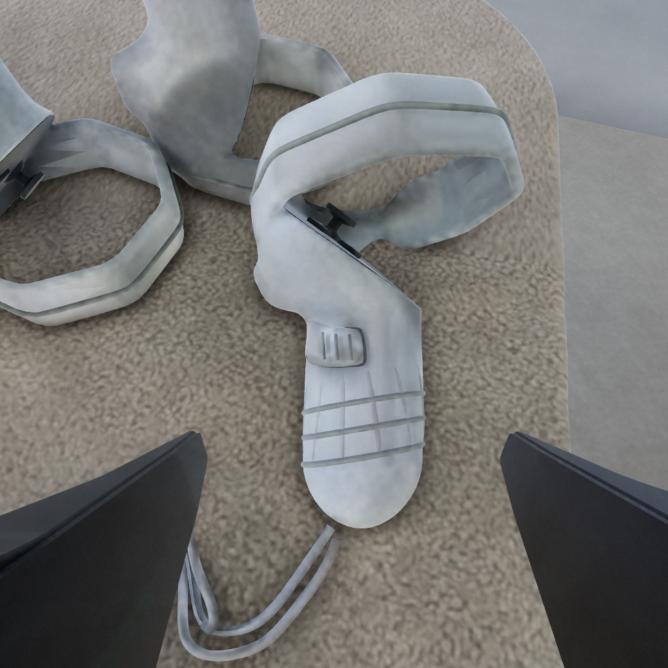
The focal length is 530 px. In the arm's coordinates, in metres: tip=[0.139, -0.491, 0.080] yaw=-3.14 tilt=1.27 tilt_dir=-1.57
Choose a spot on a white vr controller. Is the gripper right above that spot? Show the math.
White vr controller: at (380, 427)
Spot straight below the gripper: (350, 475)
Gap right in the image ~ 0.009 m
Gap up in the image ~ 0.013 m
Image right, in the arm's axes = (cos(yaw), sin(yaw)) = (cos(-3.14), sin(-3.14)) = (-1.000, -0.002)
Image up, in the arm's axes = (-sin(yaw), cos(yaw)) = (0.002, -1.000)
Move = gap right * image right + gap up * image up = 0.009 * (-1.000, -0.002) + 0.013 * (0.002, -1.000) = (-0.009, -0.013) m
Goal = tip + move = (0.139, -0.491) + (-0.009, -0.013) = (0.130, -0.504) m
Distance to move = sqrt((-0.009)**2 + (-0.013)**2) = 0.016 m
Lined up (within 0.02 m)? 0.016 < 0.02, so yes
